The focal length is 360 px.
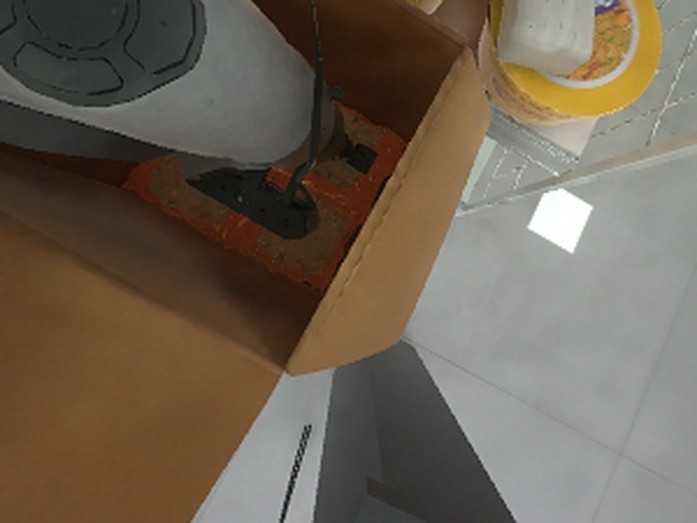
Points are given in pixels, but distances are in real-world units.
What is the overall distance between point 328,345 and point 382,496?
3.21 inches

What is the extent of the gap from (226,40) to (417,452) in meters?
0.359

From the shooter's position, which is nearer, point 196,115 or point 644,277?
point 196,115

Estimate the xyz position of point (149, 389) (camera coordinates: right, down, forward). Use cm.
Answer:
(-8.0, 5.0, 18.5)

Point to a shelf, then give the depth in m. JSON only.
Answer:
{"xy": [561, 138], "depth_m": 0.319}

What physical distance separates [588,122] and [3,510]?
446 mm

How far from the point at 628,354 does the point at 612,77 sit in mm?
866

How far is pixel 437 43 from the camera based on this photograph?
9.09 inches

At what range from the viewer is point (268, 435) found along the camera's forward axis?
2.873ft

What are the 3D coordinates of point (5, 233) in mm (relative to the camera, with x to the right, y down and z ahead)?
(-167, -20, 217)

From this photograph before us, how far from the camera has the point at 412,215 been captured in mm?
243

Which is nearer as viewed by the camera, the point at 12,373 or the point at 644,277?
the point at 12,373

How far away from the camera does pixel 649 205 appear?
2.684ft

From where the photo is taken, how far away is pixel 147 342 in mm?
202

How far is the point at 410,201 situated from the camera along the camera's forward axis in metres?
0.234

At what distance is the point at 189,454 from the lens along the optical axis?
173mm

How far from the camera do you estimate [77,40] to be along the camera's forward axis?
0.129m

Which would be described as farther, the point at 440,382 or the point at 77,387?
the point at 440,382
